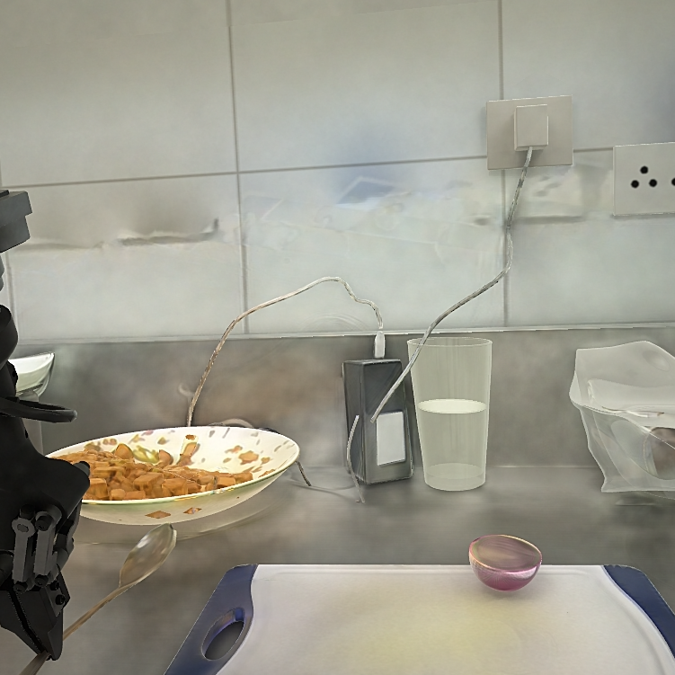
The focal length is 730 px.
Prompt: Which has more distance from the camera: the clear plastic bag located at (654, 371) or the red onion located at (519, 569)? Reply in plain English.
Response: The clear plastic bag is deeper.

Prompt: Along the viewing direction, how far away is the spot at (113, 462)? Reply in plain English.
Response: The camera is 69.9 centimeters from the spot at (113, 462).

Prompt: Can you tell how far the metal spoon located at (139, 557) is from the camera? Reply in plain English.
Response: It's about 52.6 centimeters away.

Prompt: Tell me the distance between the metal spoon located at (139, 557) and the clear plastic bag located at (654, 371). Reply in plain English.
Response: Approximately 51.7 centimeters.

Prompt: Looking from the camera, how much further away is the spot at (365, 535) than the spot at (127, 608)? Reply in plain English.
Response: That's about 11.4 centimeters.

